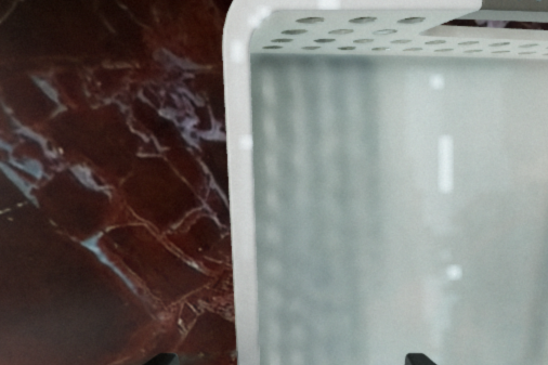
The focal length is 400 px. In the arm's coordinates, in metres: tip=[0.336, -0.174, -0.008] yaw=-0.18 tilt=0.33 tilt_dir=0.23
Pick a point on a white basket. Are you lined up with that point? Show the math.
White basket: at (340, 200)
Spot straight below the gripper: (240, 228)
Offset right in the picture ≈ 0.048 m
Offset up in the picture ≈ 0.008 m
Picture right, in the arm's axes = (cos(yaw), sin(yaw)) = (cos(-0.18), sin(-0.18)) = (0.984, -0.179)
Picture up, in the arm's axes = (-sin(yaw), cos(yaw)) = (0.179, 0.984)
Move = offset right × picture right + offset up × picture up = 0.048 × (0.984, -0.179) + 0.008 × (0.179, 0.984) = (0.049, -0.001) m
Goal = tip + move = (0.336, -0.174) + (0.049, -0.001) = (0.385, -0.175) m
Distance to move = √(0.049² + (-0.001)²) = 0.049 m
Lined up (within 0.02 m)? 0.049 ≥ 0.02, so no
